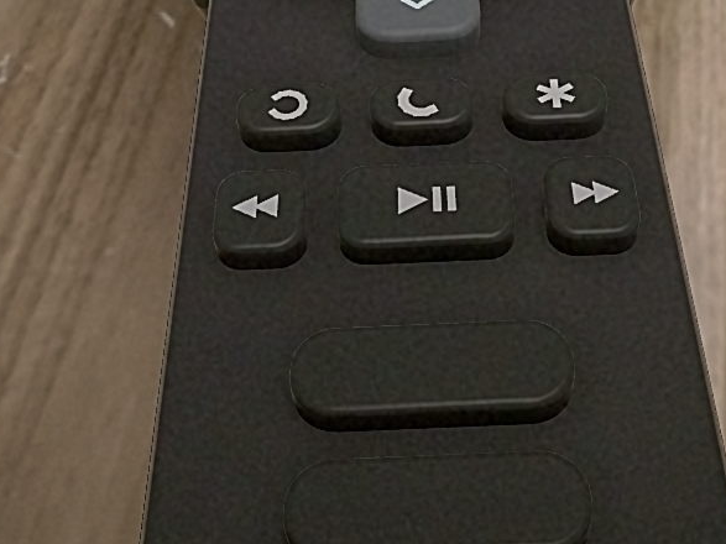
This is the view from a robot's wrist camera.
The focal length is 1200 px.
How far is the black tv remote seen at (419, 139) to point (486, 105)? About 0.3 in.
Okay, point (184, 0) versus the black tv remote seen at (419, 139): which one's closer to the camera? It looks like the black tv remote seen at (419, 139) is nearer.
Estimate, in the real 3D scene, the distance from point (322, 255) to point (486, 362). Around 0.7 in, point to point.
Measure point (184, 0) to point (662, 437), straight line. It's about 7.8 in.
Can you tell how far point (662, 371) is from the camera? Somewhere near 3.3 in.
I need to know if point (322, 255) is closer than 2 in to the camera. nope
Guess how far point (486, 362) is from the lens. About 3.3 in from the camera.
